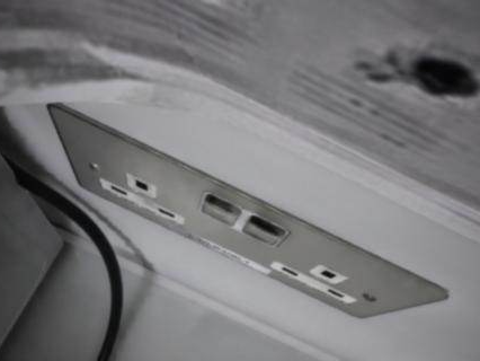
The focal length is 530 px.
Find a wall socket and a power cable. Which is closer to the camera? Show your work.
Wall socket: at (149, 176), depth ≈ 19.0 cm
Power cable: at (115, 278), depth ≈ 31.4 cm
Comparison: 19.0 < 31.4
Closer: wall socket
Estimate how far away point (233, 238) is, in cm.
21.8
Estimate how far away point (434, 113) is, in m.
0.095
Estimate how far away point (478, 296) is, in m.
0.169
